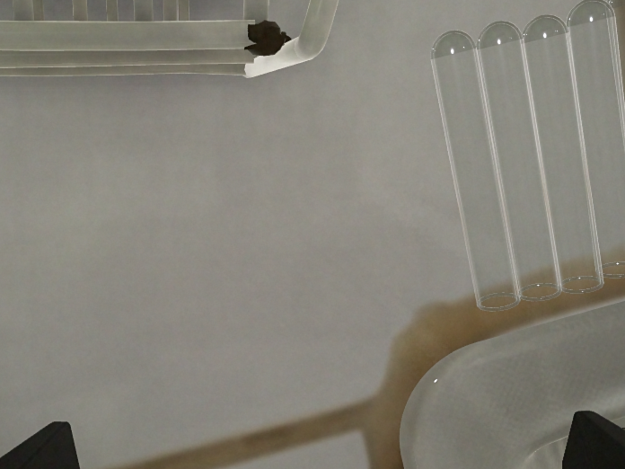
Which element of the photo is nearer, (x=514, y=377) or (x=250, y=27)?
(x=250, y=27)

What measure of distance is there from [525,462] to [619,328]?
48 millimetres

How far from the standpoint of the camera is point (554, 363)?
0.575ft

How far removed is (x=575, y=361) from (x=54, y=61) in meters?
0.154

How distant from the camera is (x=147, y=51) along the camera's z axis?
11.1cm

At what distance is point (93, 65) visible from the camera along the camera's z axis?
0.366 ft

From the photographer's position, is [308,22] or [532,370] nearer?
[308,22]

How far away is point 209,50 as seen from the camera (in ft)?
0.369

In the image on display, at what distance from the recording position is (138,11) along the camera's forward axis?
83 millimetres

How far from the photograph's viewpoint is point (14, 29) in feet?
0.258

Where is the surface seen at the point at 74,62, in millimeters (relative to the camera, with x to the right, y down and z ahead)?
(-43, -31, 110)

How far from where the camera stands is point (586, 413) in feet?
0.343

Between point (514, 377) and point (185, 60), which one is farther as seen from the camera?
point (514, 377)

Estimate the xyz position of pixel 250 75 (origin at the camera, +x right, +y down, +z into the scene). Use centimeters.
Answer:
(-1.5, -3.7, 14.4)

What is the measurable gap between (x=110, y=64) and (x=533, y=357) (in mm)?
135

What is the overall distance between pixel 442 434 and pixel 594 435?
0.079 m

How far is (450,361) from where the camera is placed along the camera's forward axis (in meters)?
0.173

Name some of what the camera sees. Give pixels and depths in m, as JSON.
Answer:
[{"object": "clear glass tube", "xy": [483, 218], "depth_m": 0.156}]
